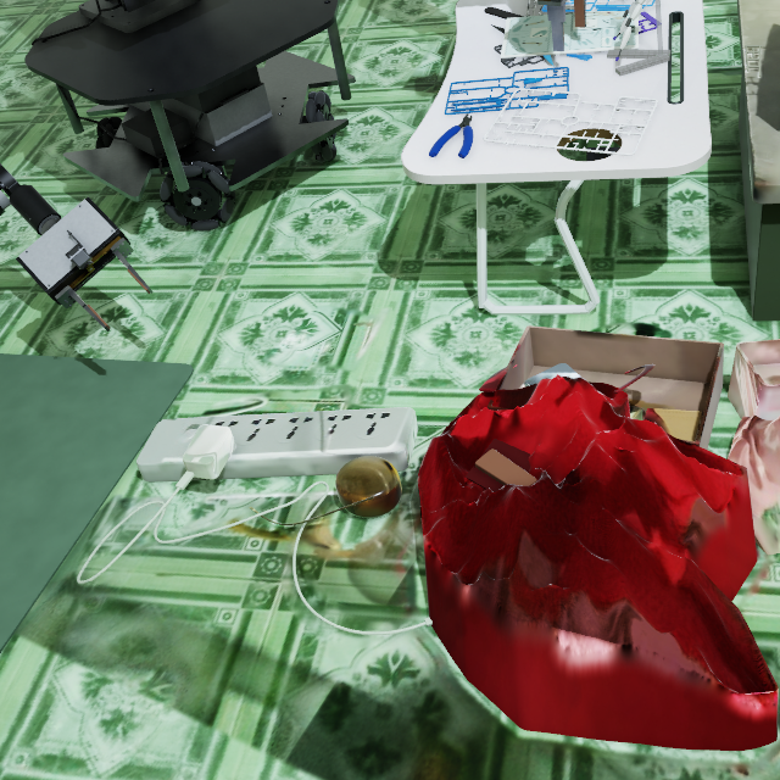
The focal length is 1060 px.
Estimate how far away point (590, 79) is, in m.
1.598
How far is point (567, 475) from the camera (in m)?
1.255
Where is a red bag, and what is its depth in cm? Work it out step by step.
Position in the image: (599, 562)
Opposite edges: (426, 575), (755, 547)
Apparent size = √((755 − 426)² + (575 − 547)²) = 330 px
Actual size ≈ 38.3 cm
Depth = focal length × actual size / apparent size = 1060 × 38.3 / 330 = 123.0 cm
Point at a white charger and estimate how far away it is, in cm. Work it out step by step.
Position in the image: (215, 445)
Opposite edges: (190, 441), (226, 460)
Apparent size = √((226 − 190)² + (460 − 441)²) = 41 px
Actual size ≈ 5.5 cm
Depth = focal length × actual size / apparent size = 1060 × 5.5 / 41 = 142.2 cm
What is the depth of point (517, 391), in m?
1.393
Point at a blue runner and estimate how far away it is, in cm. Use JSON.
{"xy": [500, 102], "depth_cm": 158.2}
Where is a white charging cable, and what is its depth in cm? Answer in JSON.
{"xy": [180, 483], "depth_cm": 140.0}
